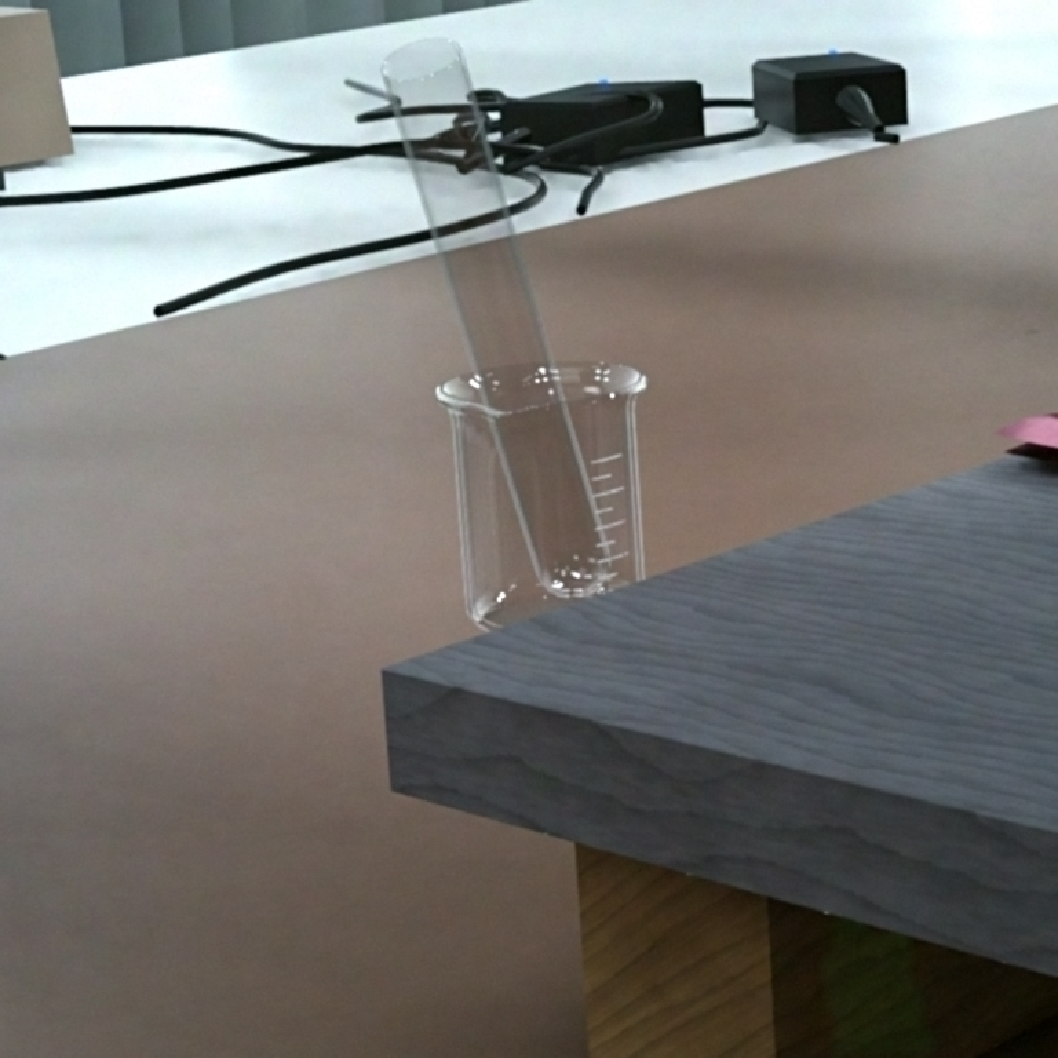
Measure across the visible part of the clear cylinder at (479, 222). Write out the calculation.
Actual size ≈ 1.8 cm
Opposite edges: (432, 237), (510, 214)
Size in pixels = √((510 − 432)² + (237 − 214)²) = 81 px
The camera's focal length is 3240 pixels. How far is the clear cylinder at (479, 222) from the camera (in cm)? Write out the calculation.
Depth = focal length × actual size / size in pixels = 3240 × 1.8 / 81 = 72.0 cm
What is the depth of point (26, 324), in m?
1.241
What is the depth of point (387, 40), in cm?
219.9
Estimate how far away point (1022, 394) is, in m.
0.988
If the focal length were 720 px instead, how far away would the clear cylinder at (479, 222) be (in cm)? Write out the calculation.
Depth = focal length × actual size / size in pixels = 720 × 1.8 / 81 = 16.0 cm
